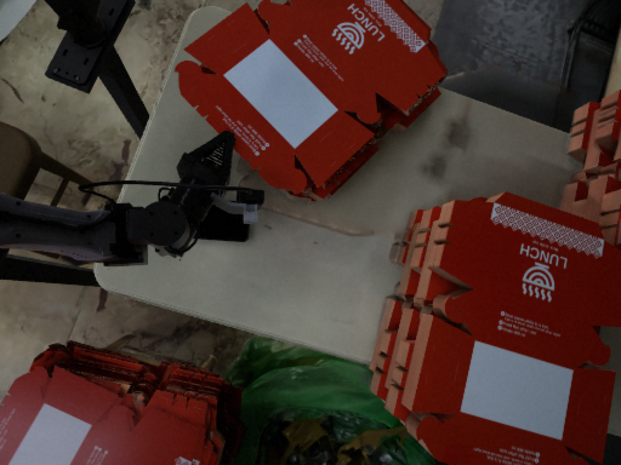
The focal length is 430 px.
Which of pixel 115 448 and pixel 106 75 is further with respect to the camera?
pixel 106 75

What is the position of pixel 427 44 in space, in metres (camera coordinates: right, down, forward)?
(0.214, -0.345, 0.793)

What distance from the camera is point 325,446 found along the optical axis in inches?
45.46

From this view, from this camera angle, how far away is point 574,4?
189.0cm

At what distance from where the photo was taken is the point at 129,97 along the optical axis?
1.036m

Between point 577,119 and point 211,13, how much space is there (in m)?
0.806

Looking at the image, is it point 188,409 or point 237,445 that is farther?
point 237,445

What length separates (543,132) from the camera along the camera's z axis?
3.101ft

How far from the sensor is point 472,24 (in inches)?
70.89

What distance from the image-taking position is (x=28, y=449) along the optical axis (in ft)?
2.753

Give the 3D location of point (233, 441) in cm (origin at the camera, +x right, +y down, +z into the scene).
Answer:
(-17.6, 47.8, 99.0)

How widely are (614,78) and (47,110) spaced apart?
1.883m

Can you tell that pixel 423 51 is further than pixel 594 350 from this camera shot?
Yes

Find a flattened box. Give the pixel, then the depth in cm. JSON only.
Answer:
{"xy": [352, 55], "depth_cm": 73.3}

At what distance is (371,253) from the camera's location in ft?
2.773

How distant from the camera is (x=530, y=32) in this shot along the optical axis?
1.836m

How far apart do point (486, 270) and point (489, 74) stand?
1408 mm

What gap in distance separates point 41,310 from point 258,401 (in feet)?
2.670
